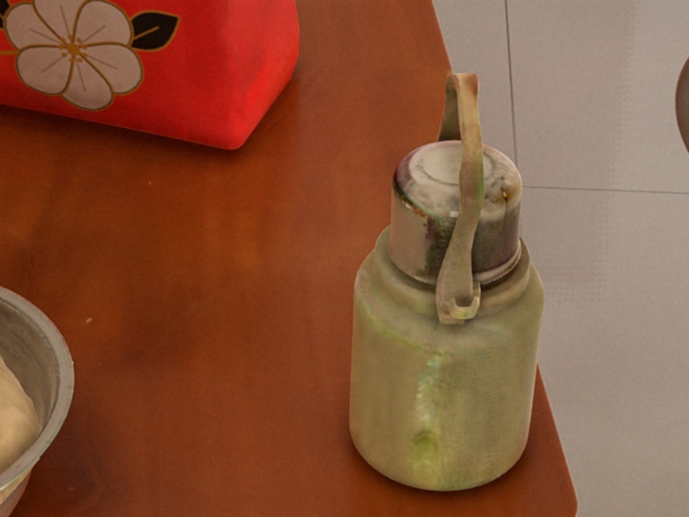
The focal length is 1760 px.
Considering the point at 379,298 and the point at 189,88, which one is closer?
the point at 379,298

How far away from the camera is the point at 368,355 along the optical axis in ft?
3.12

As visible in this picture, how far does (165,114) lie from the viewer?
123.0 centimetres

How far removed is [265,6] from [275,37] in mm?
29

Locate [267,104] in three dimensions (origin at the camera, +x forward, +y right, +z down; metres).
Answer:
(1.278, -0.056, -0.112)

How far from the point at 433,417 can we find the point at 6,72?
18.22 inches

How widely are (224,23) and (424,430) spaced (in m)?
0.36

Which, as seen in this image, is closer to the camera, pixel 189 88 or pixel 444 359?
pixel 444 359

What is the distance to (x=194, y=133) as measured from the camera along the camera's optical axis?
1236 millimetres

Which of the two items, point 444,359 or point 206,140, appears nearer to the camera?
point 444,359

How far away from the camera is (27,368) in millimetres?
994

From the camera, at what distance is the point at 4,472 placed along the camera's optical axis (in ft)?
2.93

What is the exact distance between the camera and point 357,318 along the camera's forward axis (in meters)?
0.95

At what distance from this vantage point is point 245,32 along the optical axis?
47.72 inches

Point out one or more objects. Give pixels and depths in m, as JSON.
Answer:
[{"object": "pale green flask", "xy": [449, 400], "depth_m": 0.939}]

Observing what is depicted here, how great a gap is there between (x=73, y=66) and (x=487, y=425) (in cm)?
43.9

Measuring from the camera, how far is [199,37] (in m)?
1.19

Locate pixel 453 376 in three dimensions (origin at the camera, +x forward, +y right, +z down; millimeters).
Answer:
(929, 58, 63)
